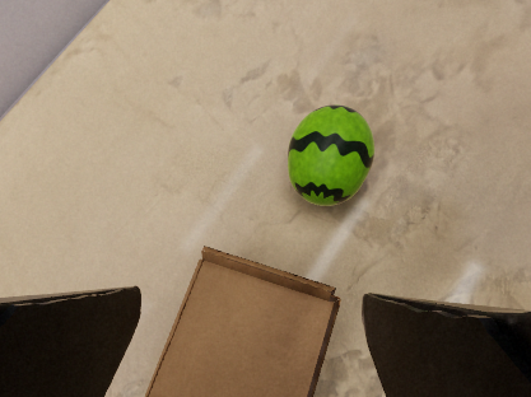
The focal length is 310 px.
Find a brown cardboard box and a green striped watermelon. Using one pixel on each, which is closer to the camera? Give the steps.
Brown cardboard box: pixel (223, 364), depth ≈ 20.3 cm
Green striped watermelon: pixel (313, 148), depth ≈ 23.0 cm
Compare the depths: 20.3 < 23.0
Closer: brown cardboard box
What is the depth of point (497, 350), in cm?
5.3
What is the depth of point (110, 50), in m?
0.393
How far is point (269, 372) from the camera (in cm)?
19.7
